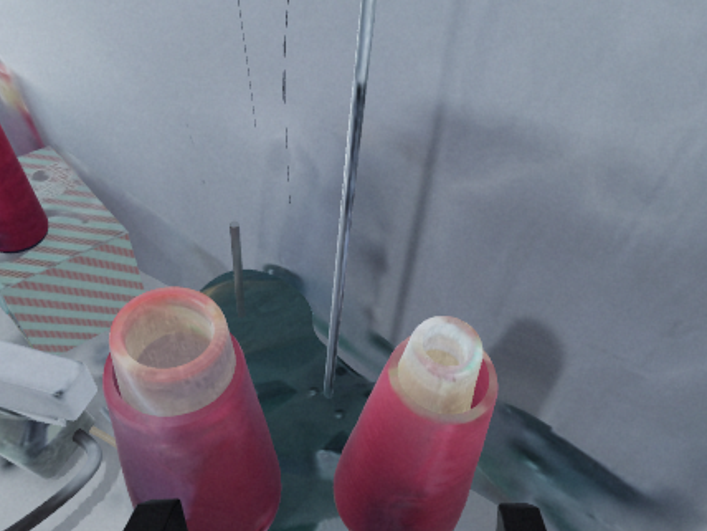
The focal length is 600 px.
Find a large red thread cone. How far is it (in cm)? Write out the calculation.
Position in the image: (395, 477)
Opposite edges: (363, 407), (477, 464)
Size in pixels = √((477 − 363)² + (464 − 407)²) = 127 px
Physical size ≈ 5.9 cm
Depth = focal length × physical size ÷ size in pixels = 600 × 5.9 ÷ 127 = 27.9 cm
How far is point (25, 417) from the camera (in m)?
0.434
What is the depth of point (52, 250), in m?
0.456
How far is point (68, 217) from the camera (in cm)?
47.8
